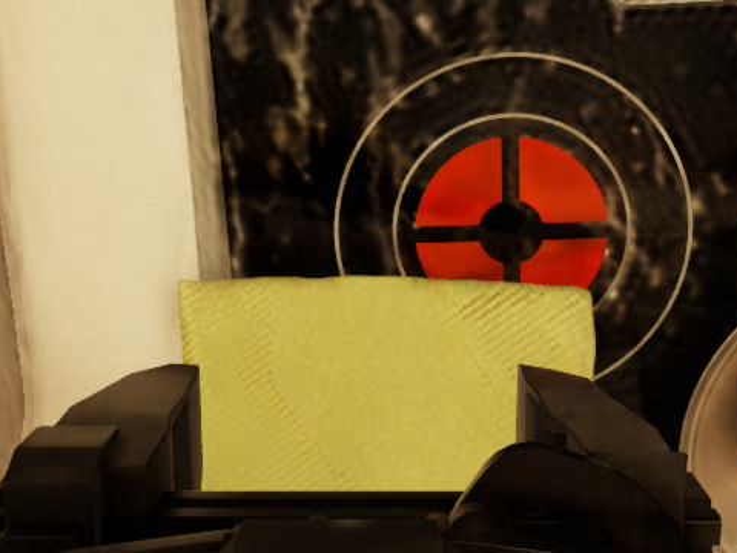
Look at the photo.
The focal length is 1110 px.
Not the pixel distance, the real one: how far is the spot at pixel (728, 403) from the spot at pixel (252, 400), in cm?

12.4

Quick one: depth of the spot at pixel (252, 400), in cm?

29.5

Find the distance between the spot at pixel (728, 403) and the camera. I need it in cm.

28.2

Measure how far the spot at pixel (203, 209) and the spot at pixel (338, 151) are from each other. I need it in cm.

3.8

